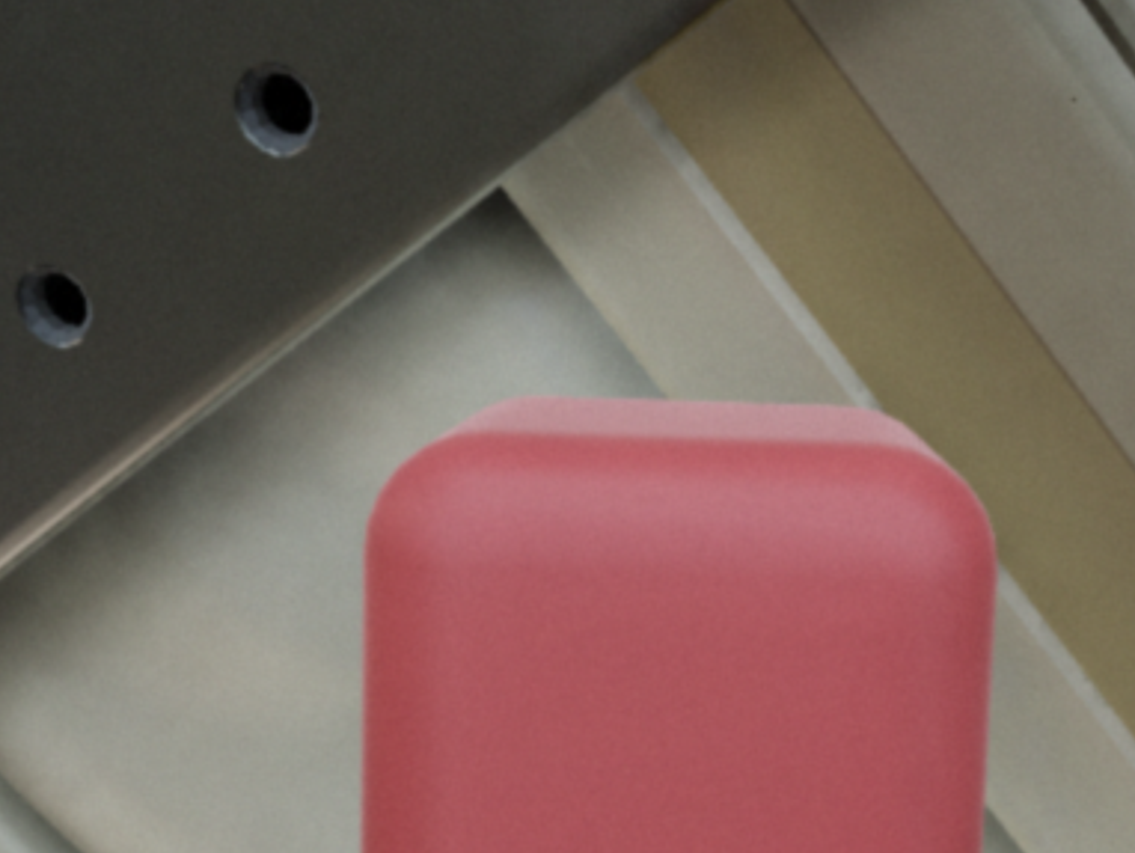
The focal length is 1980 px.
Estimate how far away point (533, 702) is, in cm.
7.7
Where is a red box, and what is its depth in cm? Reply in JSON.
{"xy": [589, 729], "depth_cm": 7.7}
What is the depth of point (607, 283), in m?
0.15
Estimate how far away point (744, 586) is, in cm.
7.6
